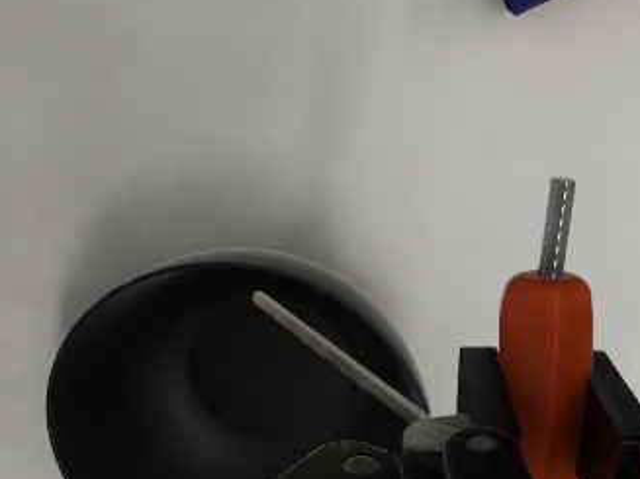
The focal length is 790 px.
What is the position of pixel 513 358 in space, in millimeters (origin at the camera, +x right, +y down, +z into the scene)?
(36, 22, 144)

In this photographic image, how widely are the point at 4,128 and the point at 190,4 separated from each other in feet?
0.326

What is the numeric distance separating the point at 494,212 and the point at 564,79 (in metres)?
0.068

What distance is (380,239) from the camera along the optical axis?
0.378 meters

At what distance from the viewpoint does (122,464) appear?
1.304ft

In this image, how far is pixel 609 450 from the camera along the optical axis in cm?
12.7

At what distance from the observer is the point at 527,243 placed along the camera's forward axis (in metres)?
0.367

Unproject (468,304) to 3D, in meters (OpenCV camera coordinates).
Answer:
(0.073, 0.032, 0.382)

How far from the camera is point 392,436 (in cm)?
38.8

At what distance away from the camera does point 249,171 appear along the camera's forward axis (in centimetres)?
37.7

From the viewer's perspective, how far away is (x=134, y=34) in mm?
361

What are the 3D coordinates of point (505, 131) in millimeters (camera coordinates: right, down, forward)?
(84, -49, 351)

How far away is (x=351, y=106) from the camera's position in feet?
1.177

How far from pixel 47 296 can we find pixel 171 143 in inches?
3.93

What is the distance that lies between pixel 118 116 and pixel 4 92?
0.153ft

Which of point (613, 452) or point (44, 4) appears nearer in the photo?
point (613, 452)

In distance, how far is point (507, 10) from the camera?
33.0 centimetres

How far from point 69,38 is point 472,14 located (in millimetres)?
173

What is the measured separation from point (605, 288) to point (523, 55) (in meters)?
0.118
